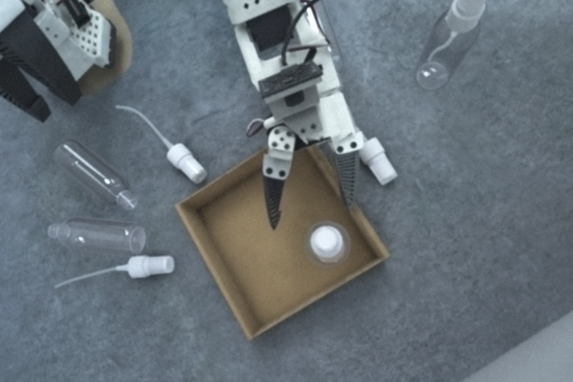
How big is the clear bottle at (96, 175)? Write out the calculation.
True size ≈ 10.7 cm
Edge pixels: (59, 145), (134, 206)
Size in the image = √((134 - 59)² + (206 - 145)²) = 97 px
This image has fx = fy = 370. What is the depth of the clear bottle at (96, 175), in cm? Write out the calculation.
Distance from the camera = focal length × true size / size in the image = 370 × 10.7 / 97 = 40.8 cm
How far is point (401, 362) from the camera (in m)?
0.357
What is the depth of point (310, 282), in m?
0.379
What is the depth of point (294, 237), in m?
0.387
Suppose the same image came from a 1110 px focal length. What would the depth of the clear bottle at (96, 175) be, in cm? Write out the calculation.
Distance from the camera = focal length × true size / size in the image = 1110 × 10.7 / 97 = 122.4 cm
